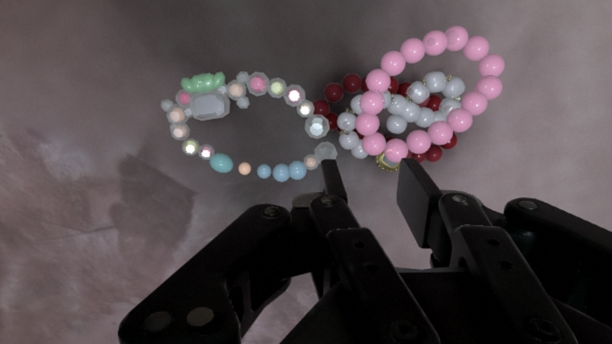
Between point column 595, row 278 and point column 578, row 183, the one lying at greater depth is point column 578, row 183.
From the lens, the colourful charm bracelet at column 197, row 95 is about 20.2 centimetres away.
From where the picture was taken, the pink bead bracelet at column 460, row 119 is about 19.2 centimetres away.
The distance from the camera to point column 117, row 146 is 22.2 centimetres.
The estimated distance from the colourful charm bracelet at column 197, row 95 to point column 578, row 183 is 22.7 centimetres.
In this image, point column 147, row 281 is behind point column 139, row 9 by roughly 6.4 centimetres.
